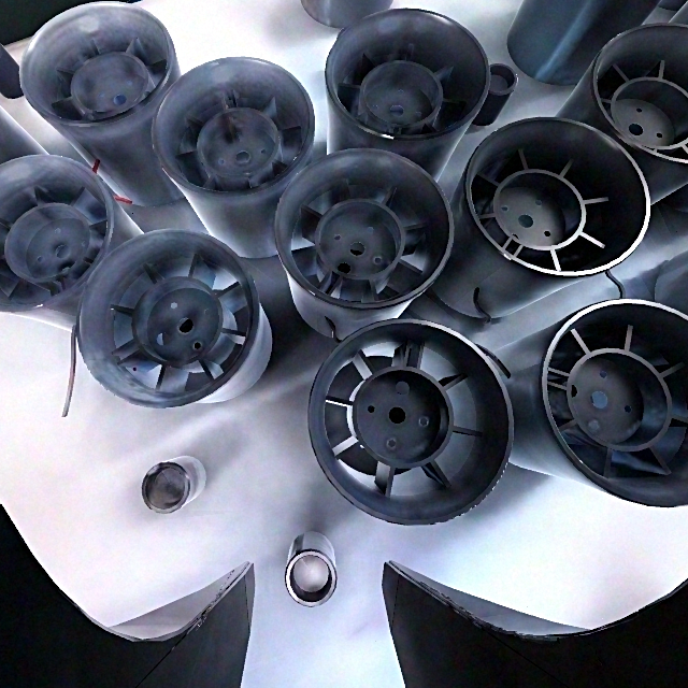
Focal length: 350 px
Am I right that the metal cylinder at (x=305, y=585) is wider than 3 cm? Nope.
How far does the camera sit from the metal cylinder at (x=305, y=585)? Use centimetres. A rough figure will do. 12 cm.
